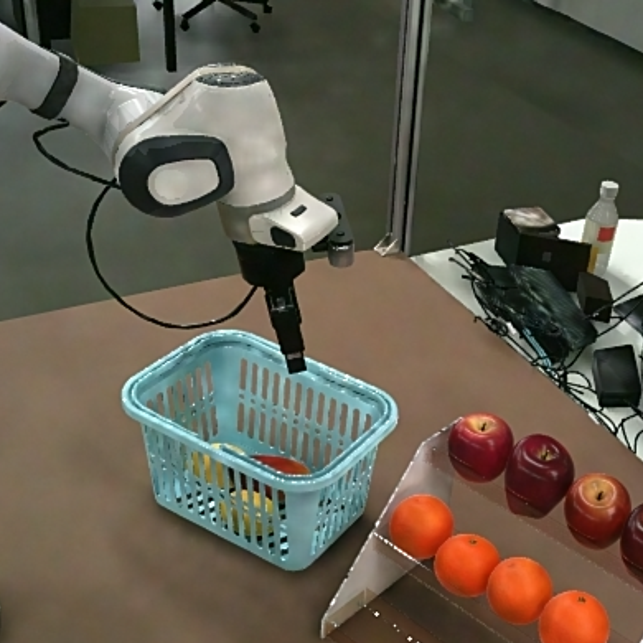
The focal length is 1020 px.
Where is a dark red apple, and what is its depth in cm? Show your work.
Location: (539, 464)
Opposite edges: (522, 499), (557, 442)
Span in pixels = √((557 - 522)² + (499 - 442)²) = 67 px
Physical span ≈ 8.1 cm
Depth = focal length · physical span / span in pixels = 1020 · 8.1 / 67 = 123.3 cm
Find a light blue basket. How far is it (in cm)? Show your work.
Location: (225, 376)
Opposite edges: (123, 388), (367, 494)
Span in pixels = √((367 - 123)² + (494 - 388)²) = 266 px
Physical span ≈ 36.0 cm
Depth = focal length · physical span / span in pixels = 1020 · 36.0 / 266 = 138.0 cm
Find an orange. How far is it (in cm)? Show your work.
Location: (513, 577)
Opposite edges: (501, 617), (536, 562)
Span in pixels = √((536 - 501)² + (617 - 562)²) = 65 px
Physical span ≈ 7.3 cm
Depth = focal length · physical span / span in pixels = 1020 · 7.3 / 65 = 114.6 cm
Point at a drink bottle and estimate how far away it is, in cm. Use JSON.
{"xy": [599, 225], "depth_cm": 205.8}
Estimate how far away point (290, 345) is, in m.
1.168
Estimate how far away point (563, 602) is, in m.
1.116
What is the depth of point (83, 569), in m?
1.305
